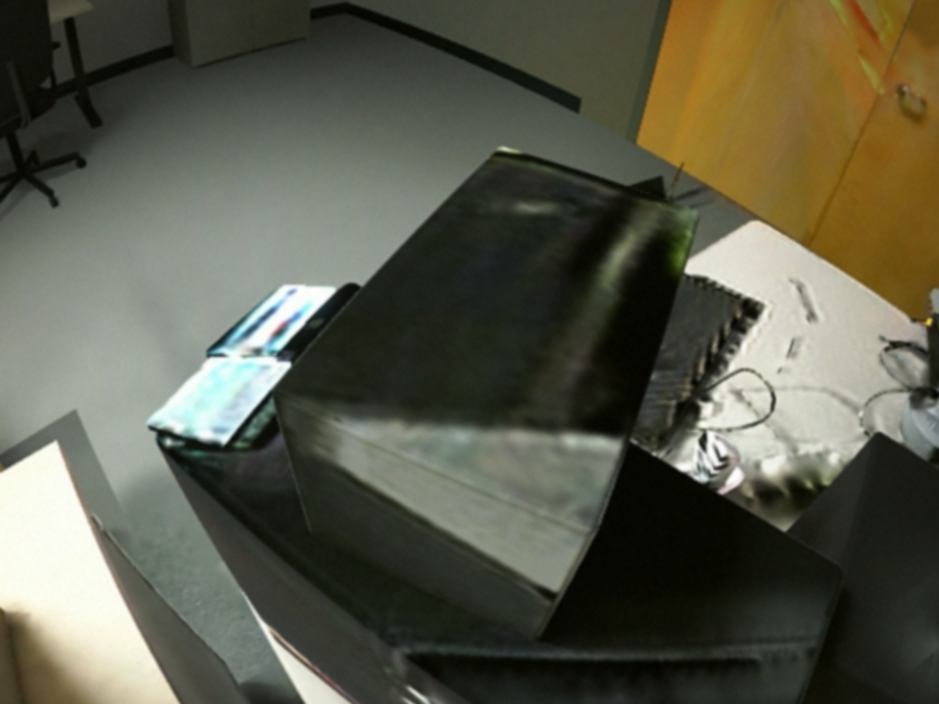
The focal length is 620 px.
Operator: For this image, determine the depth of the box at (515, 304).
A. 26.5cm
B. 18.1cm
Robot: A.
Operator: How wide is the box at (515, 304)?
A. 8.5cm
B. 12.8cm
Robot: B.
